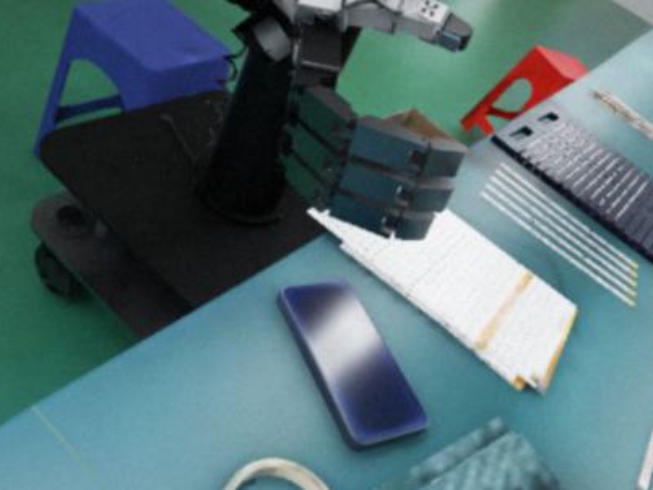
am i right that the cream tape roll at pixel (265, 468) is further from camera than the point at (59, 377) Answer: nope
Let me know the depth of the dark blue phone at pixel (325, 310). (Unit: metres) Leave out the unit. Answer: 0.549
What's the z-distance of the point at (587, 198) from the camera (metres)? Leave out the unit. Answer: 0.957
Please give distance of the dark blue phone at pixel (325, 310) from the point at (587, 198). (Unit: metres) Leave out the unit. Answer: 0.584
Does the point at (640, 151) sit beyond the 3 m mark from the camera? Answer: nope
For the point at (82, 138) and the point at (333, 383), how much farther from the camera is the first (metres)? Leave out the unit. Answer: 0.624
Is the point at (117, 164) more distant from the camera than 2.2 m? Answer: nope
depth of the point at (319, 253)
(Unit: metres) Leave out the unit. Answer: 0.626
